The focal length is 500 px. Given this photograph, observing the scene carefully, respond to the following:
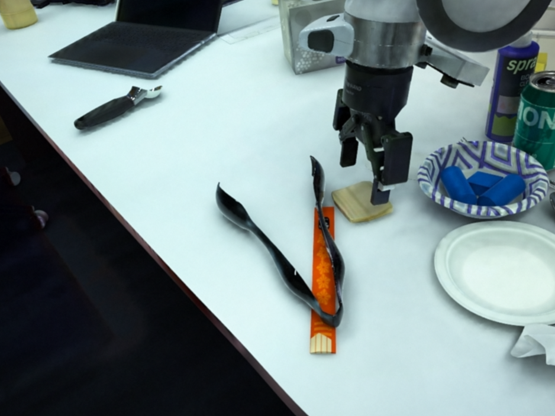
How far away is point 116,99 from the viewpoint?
0.95 meters

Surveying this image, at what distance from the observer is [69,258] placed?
1.79 m

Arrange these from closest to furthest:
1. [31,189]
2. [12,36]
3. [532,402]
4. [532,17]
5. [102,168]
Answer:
[532,17]
[532,402]
[102,168]
[12,36]
[31,189]

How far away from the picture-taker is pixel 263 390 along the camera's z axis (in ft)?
4.29

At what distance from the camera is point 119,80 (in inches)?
42.40

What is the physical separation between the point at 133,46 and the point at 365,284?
2.921ft

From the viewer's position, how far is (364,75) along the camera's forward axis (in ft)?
1.75

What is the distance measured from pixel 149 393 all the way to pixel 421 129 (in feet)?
3.28

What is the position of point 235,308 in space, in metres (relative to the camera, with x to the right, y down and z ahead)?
(-0.047, 0.112, 0.564)

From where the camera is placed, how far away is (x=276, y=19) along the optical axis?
48.82 inches

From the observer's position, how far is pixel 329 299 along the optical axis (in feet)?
1.81

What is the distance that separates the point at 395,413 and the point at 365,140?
29.3 centimetres

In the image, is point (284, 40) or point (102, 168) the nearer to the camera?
point (102, 168)

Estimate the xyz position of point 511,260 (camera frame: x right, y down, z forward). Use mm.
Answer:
(261, 58, 564)

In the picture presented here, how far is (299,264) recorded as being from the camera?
1.978 feet

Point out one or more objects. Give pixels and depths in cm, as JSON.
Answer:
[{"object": "wooden square", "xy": [356, 200], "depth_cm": 66.9}, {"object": "laptop", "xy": [188, 22], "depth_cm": 122.5}, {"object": "blue cylinder", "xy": [514, 182], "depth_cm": 61.9}, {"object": "plate", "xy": [535, 289], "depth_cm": 53.1}, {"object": "yellow bottle", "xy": [15, 7], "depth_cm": 140.6}]

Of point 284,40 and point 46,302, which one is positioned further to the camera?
point 46,302

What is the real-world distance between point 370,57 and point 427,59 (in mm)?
82
